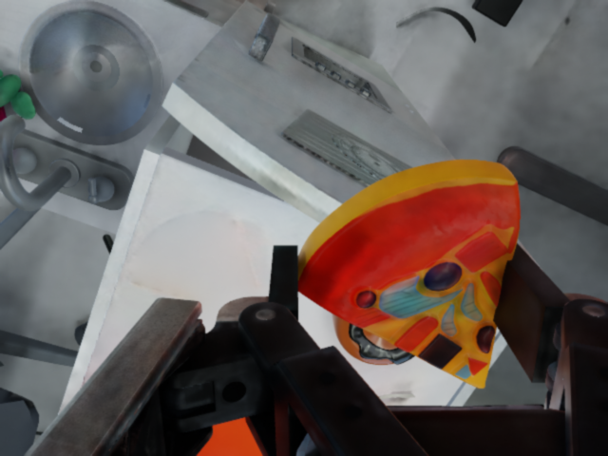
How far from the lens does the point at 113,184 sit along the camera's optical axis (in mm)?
702

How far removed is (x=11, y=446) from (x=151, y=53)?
661 millimetres

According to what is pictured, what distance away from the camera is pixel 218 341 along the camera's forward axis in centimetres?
12.3

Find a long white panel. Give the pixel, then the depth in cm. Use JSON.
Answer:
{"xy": [329, 147], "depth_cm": 33.6}

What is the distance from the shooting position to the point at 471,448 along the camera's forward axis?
88 mm

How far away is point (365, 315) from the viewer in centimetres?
16.0

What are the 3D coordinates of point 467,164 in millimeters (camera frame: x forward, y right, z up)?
(151, 43, 17)

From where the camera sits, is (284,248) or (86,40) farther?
(86,40)

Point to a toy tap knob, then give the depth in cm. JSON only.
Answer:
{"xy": [100, 192], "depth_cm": 67.4}

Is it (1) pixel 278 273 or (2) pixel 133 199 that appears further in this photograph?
(2) pixel 133 199

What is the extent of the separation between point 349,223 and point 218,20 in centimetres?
64.5

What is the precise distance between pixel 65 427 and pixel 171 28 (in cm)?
62.1

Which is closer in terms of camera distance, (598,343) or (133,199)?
(598,343)

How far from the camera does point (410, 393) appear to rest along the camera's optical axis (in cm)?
38.8

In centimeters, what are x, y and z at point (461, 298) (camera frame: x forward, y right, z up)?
(15.9, 4.4, -2.0)

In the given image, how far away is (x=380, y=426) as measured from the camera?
84 millimetres

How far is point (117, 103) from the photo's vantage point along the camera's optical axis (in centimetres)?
69.5

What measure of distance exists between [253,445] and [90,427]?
0.344 m

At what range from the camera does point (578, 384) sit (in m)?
0.092
